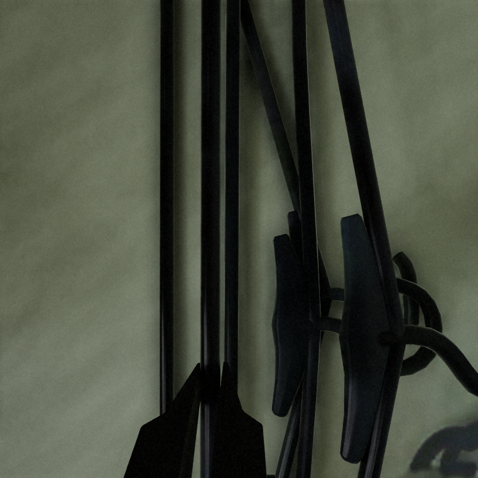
Please find the distance between the black hanger @ (290,323) and the gripper's fingertips. (Unit: m) A rough figure will do. Digits only. Answer: 0.05
